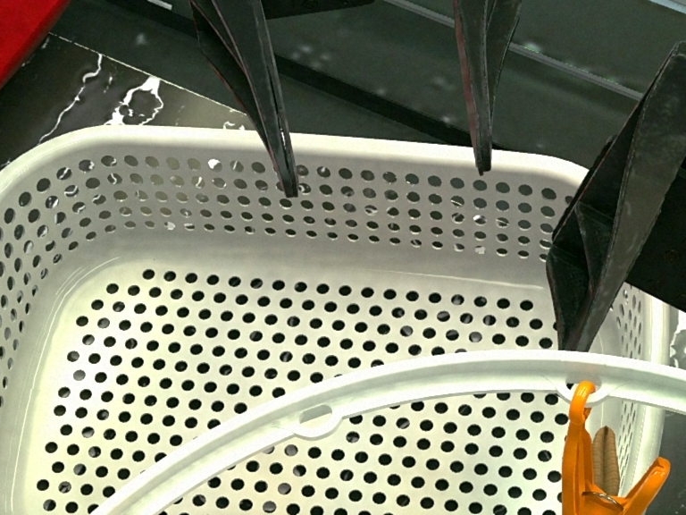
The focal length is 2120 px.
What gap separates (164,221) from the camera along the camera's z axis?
3.745 ft

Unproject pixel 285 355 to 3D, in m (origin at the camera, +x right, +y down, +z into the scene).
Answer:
(-0.030, 0.052, 1.120)

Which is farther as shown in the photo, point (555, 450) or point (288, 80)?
point (288, 80)

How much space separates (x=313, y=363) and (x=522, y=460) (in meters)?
0.123

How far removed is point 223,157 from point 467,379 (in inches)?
20.11

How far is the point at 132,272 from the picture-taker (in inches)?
45.30

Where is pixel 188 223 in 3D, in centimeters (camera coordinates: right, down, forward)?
(-8.5, -1.9, 116.8)

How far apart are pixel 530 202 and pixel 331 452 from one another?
0.163 meters

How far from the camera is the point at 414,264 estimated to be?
1131 millimetres

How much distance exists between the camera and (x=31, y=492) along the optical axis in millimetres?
1090

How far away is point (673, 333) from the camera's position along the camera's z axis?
3.614ft

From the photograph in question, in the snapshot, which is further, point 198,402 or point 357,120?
point 357,120

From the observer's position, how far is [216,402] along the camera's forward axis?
43.70 inches

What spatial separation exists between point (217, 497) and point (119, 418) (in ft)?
0.242

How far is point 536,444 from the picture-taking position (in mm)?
1073

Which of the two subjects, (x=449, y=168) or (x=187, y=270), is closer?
(x=449, y=168)

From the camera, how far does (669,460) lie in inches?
41.95
